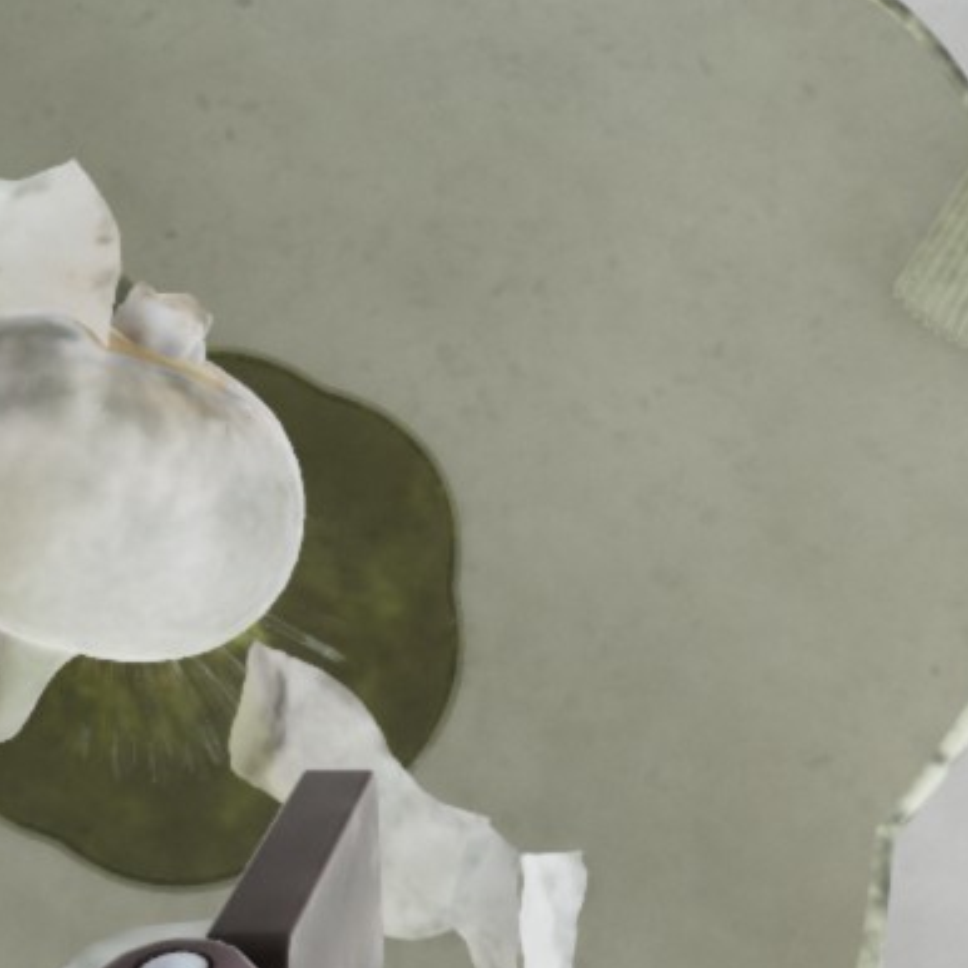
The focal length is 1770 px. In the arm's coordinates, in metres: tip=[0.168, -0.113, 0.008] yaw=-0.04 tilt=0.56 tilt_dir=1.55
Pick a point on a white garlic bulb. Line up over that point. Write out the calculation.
White garlic bulb: pixel (43, 405)
Spot straight below the gripper: (783, 869)
Offset right in the image ≈ -0.086 m
Offset up in the image ≈ 0.047 m
Image right, in the arm's axes = (cos(yaw), sin(yaw)) = (cos(-0.04), sin(-0.04)) = (0.999, -0.040)
Image up, in the arm's axes = (-sin(yaw), cos(yaw)) = (0.040, 0.999)
Move = offset right * image right + offset up * image up = -0.086 * (0.999, -0.040) + 0.047 * (0.040, 0.999) = (-0.084, 0.050) m
New position = tip + move = (0.168, -0.113) + (-0.084, 0.050) = (0.084, -0.063) m
Distance to move = sqrt((-0.084)^2 + 0.050^2) = 0.098 m
Lined up before moving (within 0.02 m)? 0.098 >= 0.02, so no
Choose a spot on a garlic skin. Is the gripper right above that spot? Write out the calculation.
Garlic skin: pixel (319, 713)
Spot straight below the gripper: (783, 869)
Offset right in the image ≈ -0.063 m
Offset up in the image ≈ 0.020 m
Image right, in the arm's axes = (cos(yaw), sin(yaw)) = (cos(-0.04), sin(-0.04)) = (0.999, -0.040)
Image up, in the arm's axes = (-sin(yaw), cos(yaw)) = (0.040, 0.999)
Move = offset right * image right + offset up * image up = -0.063 * (0.999, -0.040) + 0.020 * (0.040, 0.999) = (-0.062, 0.023) m
New position = tip + move = (0.168, -0.113) + (-0.062, 0.023) = (0.106, -0.090) m
Distance to move = sqrt((-0.062)^2 + 0.023^2) = 0.066 m
Lined up (within 0.02 m)? 0.066 >= 0.02, so no
